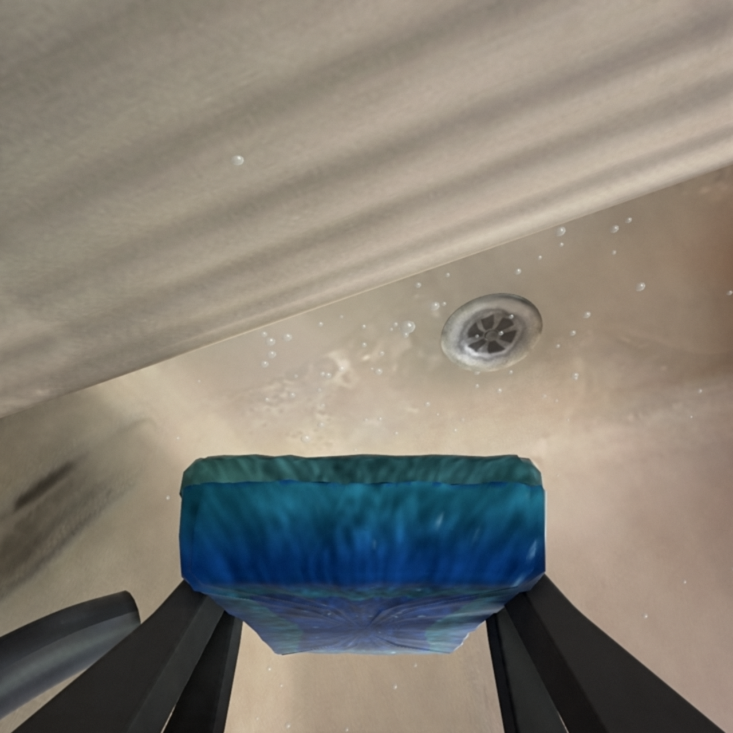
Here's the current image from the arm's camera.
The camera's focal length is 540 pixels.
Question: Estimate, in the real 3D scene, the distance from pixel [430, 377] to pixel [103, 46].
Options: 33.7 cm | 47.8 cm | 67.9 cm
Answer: 33.7 cm

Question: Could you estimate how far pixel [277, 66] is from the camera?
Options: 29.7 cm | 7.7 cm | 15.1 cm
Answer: 7.7 cm

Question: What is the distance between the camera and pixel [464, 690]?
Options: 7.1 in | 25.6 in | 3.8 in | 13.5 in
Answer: 13.5 in

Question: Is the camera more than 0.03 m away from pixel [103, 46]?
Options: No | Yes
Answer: Yes

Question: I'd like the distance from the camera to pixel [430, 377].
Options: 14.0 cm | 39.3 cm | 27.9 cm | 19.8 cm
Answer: 39.3 cm

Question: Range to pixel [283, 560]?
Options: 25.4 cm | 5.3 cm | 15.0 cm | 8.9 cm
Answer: 8.9 cm

